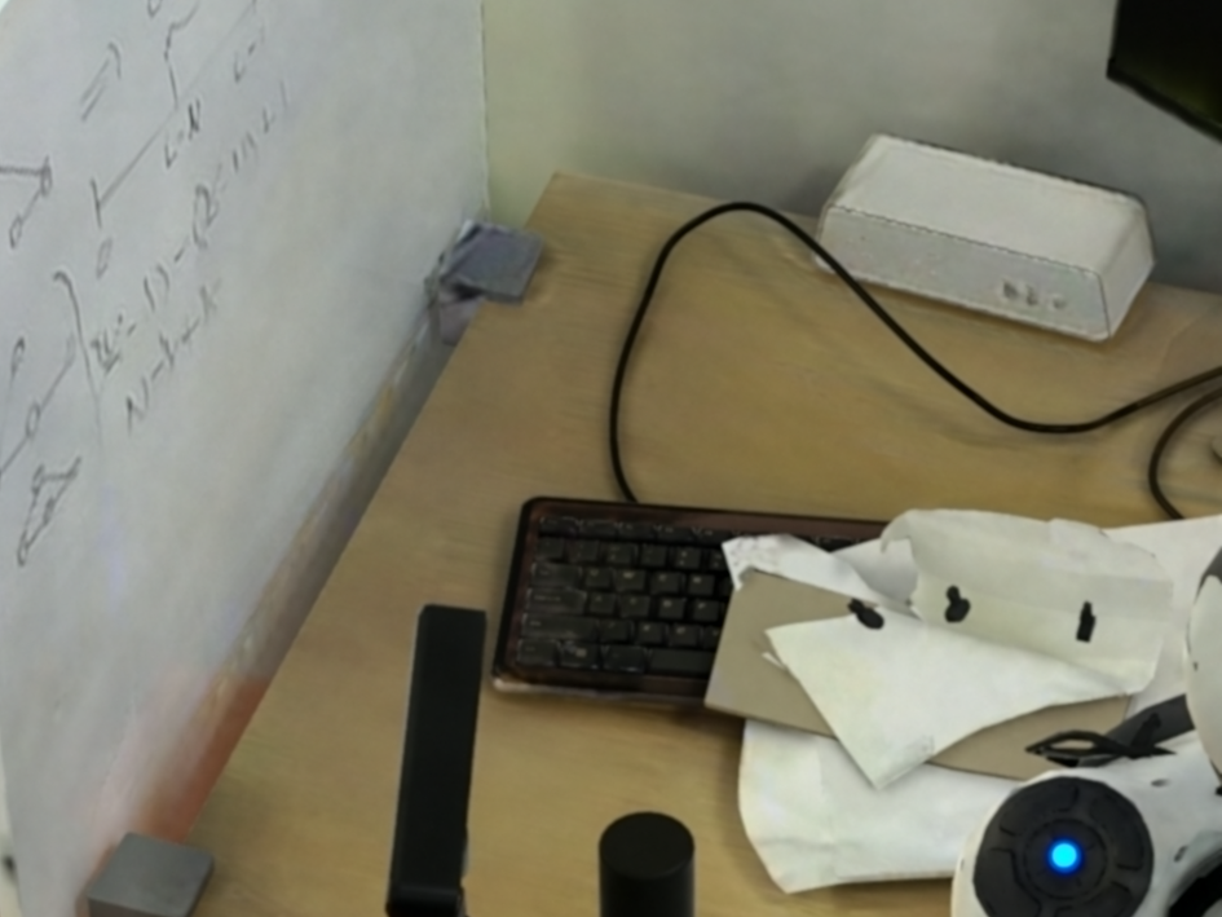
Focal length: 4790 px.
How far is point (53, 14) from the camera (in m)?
2.221
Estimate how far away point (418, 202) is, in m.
2.821
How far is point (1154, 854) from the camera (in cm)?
187.0
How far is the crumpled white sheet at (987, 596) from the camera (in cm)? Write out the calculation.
Real span ≈ 19.7 cm
Edges: (788, 671), (1129, 543)
Span in the image = √((1129 - 788)² + (671 - 543)²) = 364 px
Depth = focal length × real span / span in the image = 4790 × 19.7 / 364 = 259.2 cm
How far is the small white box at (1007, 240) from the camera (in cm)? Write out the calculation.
Real span ≈ 19.1 cm
Edges: (831, 196), (1148, 275)
Span in the image = √((1148 - 831)² + (275 - 196)²) = 327 px
Depth = focal length × real span / span in the image = 4790 × 19.1 / 327 = 279.8 cm
